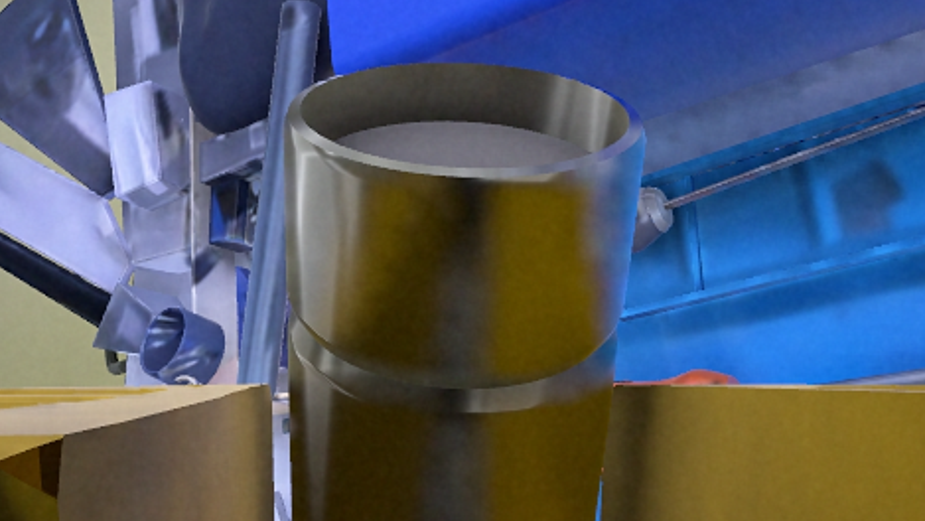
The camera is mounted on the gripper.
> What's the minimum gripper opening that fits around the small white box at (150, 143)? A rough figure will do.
The breadth of the small white box at (150, 143) is about 4 centimetres.
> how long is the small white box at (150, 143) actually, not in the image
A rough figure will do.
The physical length of the small white box at (150, 143) comes to roughly 6 centimetres.
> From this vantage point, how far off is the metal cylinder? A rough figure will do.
Looking through the camera, the metal cylinder is about 5 centimetres away.
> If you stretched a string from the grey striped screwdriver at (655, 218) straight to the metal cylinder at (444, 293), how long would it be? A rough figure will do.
Between the grey striped screwdriver at (655, 218) and the metal cylinder at (444, 293), the distance is 28 centimetres.
